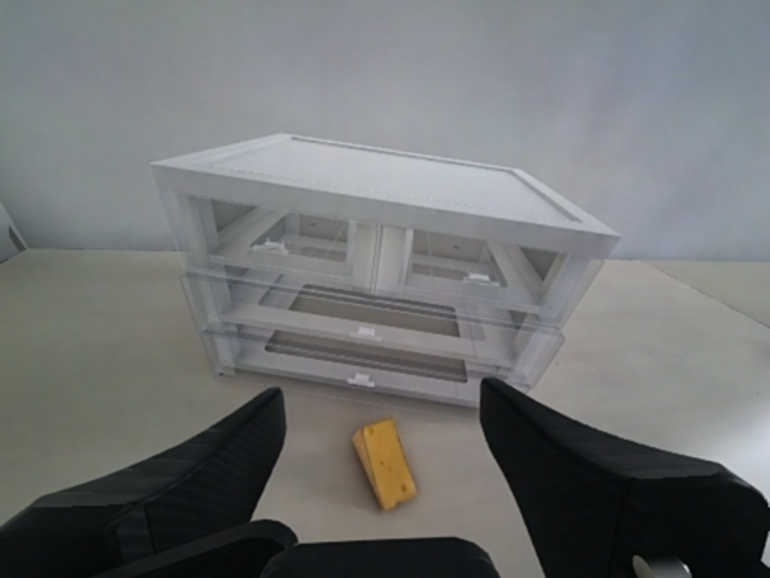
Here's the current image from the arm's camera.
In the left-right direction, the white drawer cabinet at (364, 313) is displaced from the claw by 1.4 cm to the left.
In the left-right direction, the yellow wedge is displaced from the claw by 0.5 cm to the right.
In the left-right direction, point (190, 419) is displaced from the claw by 19.3 cm to the left.
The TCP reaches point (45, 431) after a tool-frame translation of 31.1 cm to the left, 11.4 cm down and 14.0 cm forward.
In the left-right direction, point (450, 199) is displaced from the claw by 5.9 cm to the right.
